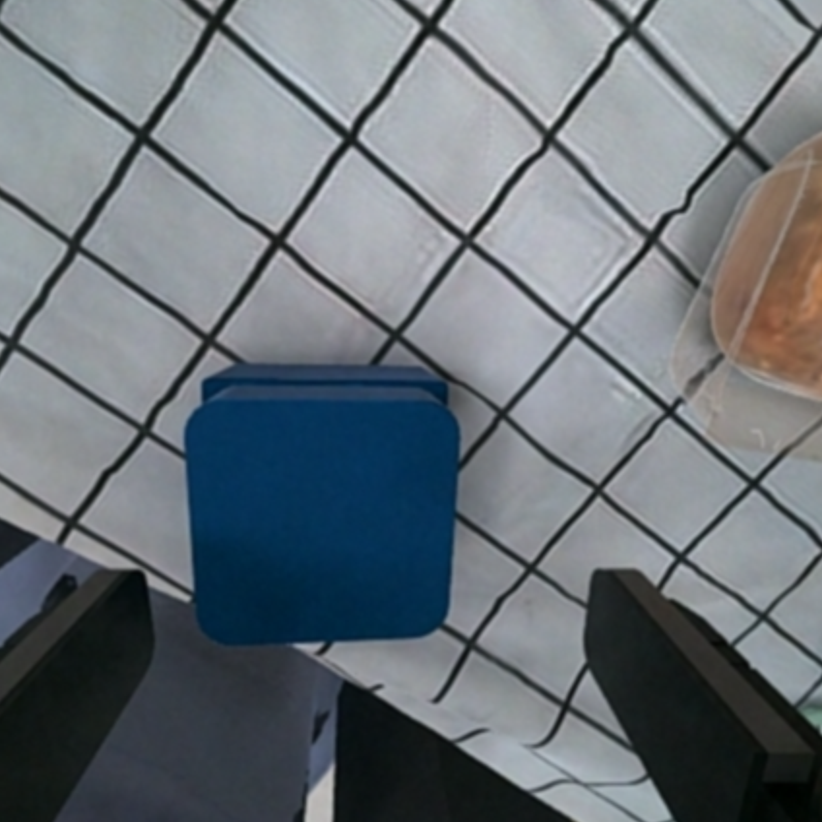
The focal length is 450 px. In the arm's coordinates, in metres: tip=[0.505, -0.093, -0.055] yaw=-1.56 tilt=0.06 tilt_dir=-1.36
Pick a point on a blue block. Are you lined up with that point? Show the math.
Blue block: pixel (328, 464)
Going straight down, the gripper lands at: (367, 556)
Gap right in the picture ≈ -0.009 m
Gap up in the picture ≈ 0.023 m
Picture right, in the arm's axes = (cos(yaw), sin(yaw)) = (cos(-1.56), sin(-1.56)) = (0.011, -1.000)
Picture up, in the arm's axes = (-sin(yaw), cos(yaw)) = (1.000, 0.011)
Move = gap right × picture right + gap up × picture up = -0.009 × (0.011, -1.000) + 0.023 × (1.000, 0.011) = (0.023, 0.009) m
Goal = tip + move = (0.505, -0.093) + (0.023, 0.009) = (0.528, -0.084) m
Distance to move = √(0.023² + 0.009²) = 0.025 m
Lined up (within 0.02 m)? 0.025 ≥ 0.02, so no
